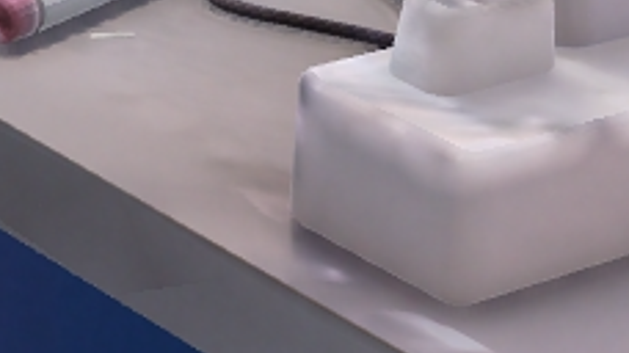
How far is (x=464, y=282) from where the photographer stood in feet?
2.21

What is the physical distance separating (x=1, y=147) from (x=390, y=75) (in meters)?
0.10

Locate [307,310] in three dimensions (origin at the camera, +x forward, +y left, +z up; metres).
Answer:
(0.677, 0.001, -0.025)

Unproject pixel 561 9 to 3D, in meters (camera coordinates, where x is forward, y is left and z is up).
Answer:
(0.712, -0.049, 0.033)

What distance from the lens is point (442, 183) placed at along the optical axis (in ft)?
2.19

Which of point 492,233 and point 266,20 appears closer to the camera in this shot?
point 492,233

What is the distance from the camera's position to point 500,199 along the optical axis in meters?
0.67

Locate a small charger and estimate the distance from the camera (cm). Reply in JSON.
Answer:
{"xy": [440, 42], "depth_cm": 68.5}

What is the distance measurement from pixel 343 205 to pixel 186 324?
4.3 centimetres

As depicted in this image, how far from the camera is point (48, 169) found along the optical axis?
0.73 metres

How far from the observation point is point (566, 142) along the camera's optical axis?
26.63 inches

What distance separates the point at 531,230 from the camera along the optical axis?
2.225 feet

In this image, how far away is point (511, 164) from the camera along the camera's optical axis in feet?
2.19

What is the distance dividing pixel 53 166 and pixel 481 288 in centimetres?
10.6

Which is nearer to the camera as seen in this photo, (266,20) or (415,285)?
(415,285)

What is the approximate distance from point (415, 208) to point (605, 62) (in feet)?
0.20

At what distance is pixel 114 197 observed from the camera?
0.72 m
